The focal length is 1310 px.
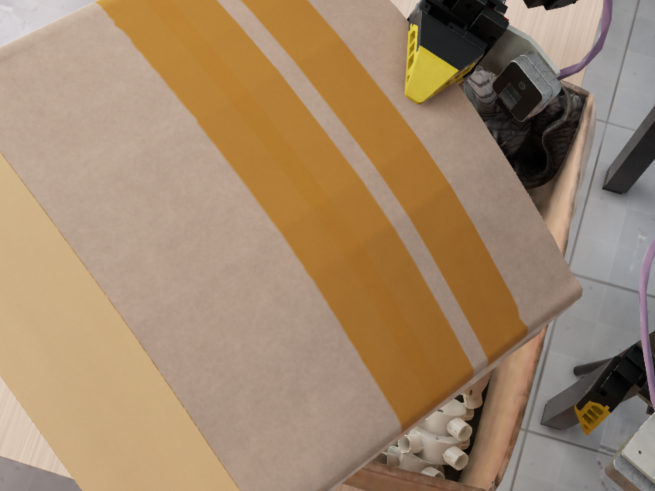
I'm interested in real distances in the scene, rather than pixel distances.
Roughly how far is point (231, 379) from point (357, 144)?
0.677 feet

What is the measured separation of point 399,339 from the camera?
955 millimetres

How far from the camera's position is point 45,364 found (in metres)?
1.052

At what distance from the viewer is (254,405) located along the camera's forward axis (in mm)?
899

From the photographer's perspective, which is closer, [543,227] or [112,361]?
[112,361]

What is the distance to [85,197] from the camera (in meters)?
0.907

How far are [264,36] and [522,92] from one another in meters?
0.212

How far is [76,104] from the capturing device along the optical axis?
93.2 cm

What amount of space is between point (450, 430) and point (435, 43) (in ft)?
2.127

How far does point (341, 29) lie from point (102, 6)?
0.598ft

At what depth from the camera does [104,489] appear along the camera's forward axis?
3.600 feet

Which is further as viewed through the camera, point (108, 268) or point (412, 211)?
point (412, 211)

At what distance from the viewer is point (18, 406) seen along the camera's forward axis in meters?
1.620

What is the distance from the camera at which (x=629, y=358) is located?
1108mm

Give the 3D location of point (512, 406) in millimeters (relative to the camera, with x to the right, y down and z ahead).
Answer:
(190, 166, 1342)

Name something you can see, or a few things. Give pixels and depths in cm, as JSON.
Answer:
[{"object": "cardboard box", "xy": [179, 257], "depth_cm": 91.1}]

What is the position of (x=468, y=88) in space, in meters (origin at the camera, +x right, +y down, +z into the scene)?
(0.148, -0.166, 1.385)

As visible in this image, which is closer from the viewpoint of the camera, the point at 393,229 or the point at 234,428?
the point at 234,428
